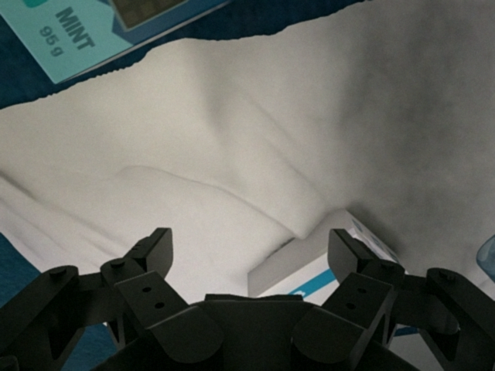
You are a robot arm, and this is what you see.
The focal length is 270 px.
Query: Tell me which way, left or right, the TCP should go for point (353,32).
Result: right
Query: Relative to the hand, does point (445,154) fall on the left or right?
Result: right
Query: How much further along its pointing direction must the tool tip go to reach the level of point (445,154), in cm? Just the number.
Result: 8.2
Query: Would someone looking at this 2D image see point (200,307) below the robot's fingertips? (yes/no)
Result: Yes.
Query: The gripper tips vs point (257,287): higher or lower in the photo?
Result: Higher.
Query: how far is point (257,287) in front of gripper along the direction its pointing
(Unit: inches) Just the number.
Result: 4.2
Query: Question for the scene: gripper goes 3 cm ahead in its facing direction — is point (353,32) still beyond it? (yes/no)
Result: Yes.
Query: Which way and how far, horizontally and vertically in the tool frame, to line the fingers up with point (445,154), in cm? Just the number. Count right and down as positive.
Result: 16.4, -4.1
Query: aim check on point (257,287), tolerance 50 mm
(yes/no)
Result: No.
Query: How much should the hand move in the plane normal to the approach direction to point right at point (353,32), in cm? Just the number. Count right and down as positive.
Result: 6.8, -12.4
